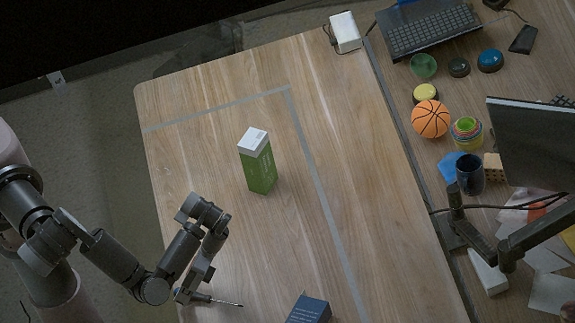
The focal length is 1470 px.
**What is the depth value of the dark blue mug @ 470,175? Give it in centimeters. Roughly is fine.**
approx. 406 cm

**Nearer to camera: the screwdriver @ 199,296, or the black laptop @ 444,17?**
the screwdriver

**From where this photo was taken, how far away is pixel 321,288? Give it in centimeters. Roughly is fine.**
approx. 396 cm

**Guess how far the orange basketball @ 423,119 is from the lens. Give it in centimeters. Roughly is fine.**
approx. 424 cm

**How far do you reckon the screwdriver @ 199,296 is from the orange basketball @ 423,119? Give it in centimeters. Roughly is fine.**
approx. 83 cm

